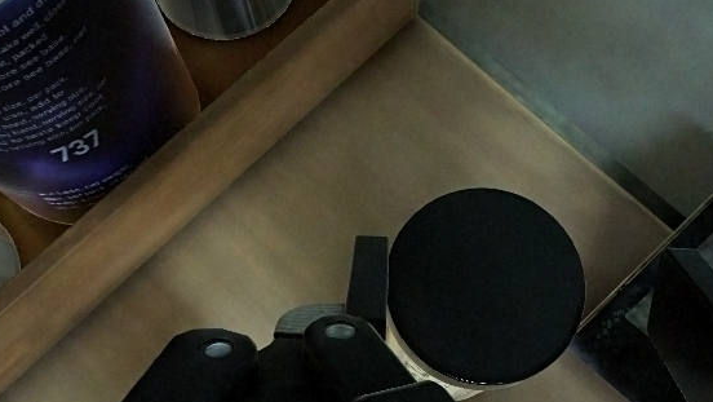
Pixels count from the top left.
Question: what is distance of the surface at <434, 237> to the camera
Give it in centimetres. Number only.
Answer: 19.3

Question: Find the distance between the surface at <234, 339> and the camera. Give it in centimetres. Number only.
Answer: 11.7

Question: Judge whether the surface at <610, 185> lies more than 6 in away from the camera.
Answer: Yes.

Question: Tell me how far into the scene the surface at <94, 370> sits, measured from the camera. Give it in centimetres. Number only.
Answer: 28.9

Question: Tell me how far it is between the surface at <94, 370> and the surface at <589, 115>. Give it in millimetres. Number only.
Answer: 216

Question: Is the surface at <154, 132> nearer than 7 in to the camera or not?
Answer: No.

